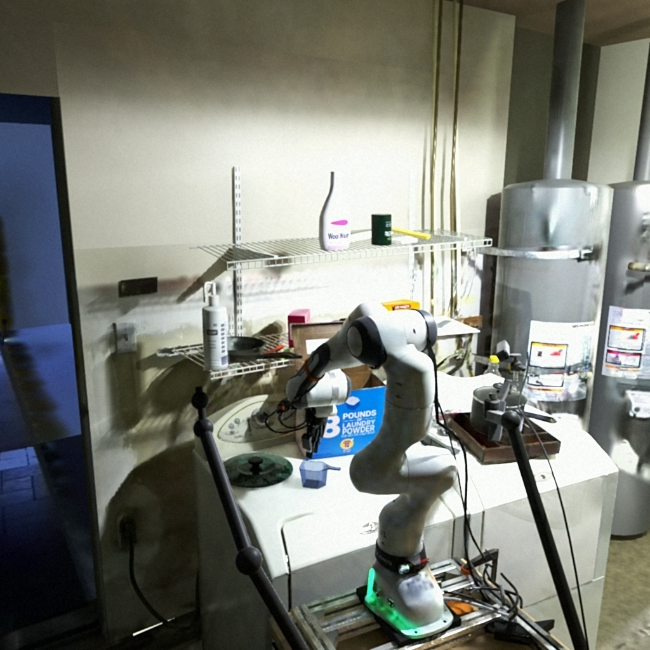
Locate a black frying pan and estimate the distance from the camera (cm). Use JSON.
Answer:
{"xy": [237, 353], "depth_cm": 207.9}

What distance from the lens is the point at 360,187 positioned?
258.9cm

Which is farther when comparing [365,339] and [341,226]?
[341,226]

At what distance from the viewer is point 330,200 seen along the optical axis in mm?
2148

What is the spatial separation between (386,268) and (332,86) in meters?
0.82

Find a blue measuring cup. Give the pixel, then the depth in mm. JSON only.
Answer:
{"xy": [317, 475], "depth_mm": 1846}

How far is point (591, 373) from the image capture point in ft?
9.11

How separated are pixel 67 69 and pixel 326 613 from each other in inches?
69.78

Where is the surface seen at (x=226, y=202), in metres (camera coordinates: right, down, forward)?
(-0.373, -0.461, 2.274)

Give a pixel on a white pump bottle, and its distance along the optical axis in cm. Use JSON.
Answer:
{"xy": [218, 316], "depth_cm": 198.4}

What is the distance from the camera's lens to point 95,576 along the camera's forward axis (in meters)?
2.39

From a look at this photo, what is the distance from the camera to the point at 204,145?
218.4 cm

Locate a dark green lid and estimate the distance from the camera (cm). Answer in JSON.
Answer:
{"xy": [246, 471], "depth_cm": 194.9}

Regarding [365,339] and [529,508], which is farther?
[529,508]

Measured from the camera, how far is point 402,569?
4.563 feet

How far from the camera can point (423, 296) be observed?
114.63 inches

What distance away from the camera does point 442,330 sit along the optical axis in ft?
8.26

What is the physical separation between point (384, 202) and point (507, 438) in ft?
3.79

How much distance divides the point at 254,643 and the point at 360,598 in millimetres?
479

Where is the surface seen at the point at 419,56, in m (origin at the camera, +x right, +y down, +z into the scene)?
(0.410, -1.169, 2.619)

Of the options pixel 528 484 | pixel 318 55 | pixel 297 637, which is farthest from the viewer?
pixel 318 55
